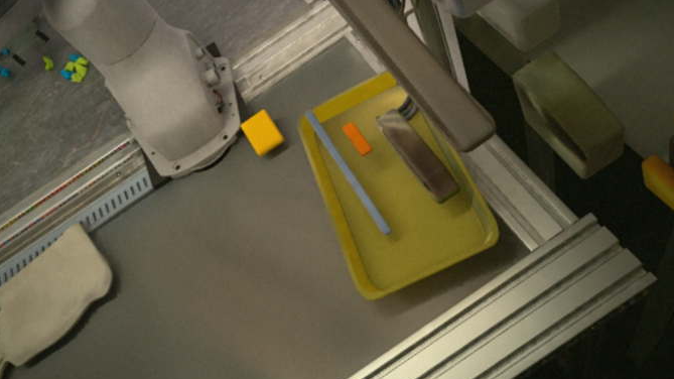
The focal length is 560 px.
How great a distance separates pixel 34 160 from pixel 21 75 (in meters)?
0.23

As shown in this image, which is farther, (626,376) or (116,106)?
(626,376)

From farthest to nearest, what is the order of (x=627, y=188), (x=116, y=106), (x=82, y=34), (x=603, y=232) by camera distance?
1. (x=627, y=188)
2. (x=116, y=106)
3. (x=82, y=34)
4. (x=603, y=232)

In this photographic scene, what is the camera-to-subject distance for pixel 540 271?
0.55 m

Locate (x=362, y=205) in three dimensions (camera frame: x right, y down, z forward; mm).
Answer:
(30, 18, 648)

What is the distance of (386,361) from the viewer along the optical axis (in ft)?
1.85

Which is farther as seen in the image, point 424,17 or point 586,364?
point 586,364

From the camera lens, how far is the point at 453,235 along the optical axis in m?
0.59

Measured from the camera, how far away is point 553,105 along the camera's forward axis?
1.753ft

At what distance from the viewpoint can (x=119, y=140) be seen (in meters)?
0.88

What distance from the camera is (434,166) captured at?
22.78 inches

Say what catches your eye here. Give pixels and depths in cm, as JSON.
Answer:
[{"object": "cream work glove", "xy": [60, 302], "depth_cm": 73.5}, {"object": "yellow box", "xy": [267, 138], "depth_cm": 73.8}, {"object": "brownish-grey block", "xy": [401, 144], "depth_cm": 60.8}, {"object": "small orange block", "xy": [364, 149], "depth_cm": 62.8}, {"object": "long blue-grey rod", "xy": [368, 203], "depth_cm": 61.8}]

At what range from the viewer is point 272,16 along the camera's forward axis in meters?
0.88

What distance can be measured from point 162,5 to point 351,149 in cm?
53.0

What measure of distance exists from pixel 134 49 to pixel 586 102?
54.7 centimetres

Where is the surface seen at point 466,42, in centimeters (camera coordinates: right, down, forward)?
(40.0, -45.1, 169.7)

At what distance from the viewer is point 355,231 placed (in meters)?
0.64

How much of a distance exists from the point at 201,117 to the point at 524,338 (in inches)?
19.38
